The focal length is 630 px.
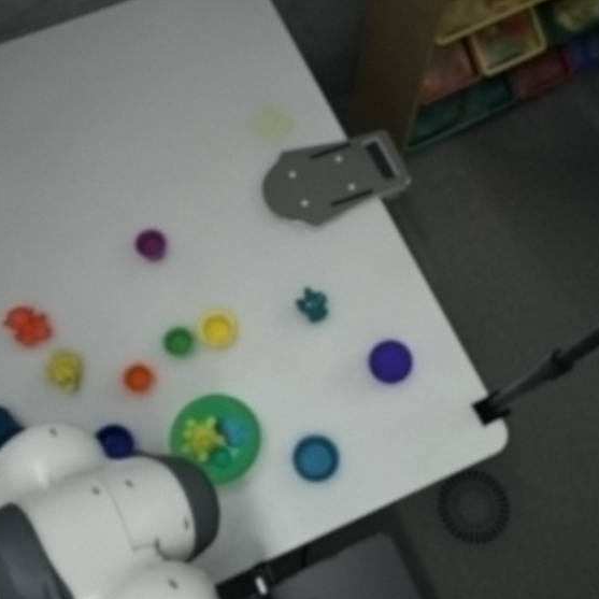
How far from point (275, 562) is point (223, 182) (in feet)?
3.268

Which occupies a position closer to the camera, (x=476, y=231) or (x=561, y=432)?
(x=561, y=432)

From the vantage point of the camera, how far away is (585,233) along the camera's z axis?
198.1cm

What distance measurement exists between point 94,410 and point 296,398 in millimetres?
367

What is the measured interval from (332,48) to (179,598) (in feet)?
5.866

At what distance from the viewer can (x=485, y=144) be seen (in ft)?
6.884

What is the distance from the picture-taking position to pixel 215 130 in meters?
1.344

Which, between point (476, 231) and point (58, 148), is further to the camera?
point (476, 231)

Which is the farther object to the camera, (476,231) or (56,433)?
(476,231)

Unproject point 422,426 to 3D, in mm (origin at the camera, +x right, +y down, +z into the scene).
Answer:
(220, 229, 1118)

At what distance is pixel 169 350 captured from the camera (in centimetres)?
115.3

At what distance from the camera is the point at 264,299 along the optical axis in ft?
3.958

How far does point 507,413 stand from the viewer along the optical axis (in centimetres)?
111.9

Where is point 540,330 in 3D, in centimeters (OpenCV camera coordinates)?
(71.4, 9.4, 186.5)

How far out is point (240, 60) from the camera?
140.9 cm

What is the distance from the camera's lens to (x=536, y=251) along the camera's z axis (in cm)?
195.9

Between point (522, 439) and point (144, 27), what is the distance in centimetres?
142.3
